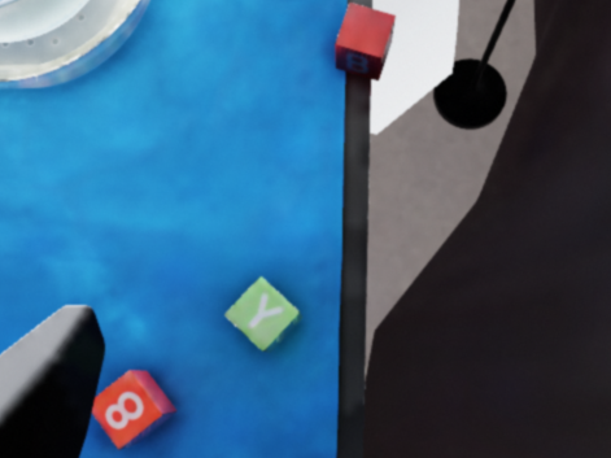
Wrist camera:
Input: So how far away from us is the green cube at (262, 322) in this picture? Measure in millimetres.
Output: The z-distance from the camera to the green cube at (262, 322) is 334 millimetres.
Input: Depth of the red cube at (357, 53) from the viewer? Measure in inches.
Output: The red cube at (357, 53) has a depth from the camera of 14.7 inches.
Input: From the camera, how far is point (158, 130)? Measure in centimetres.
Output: The distance from the camera to point (158, 130) is 39.7 centimetres.
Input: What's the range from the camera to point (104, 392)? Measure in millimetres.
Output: Along the camera's viewing axis, point (104, 392) is 331 millimetres out.
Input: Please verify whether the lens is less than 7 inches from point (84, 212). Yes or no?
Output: no
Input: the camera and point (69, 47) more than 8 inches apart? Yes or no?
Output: yes
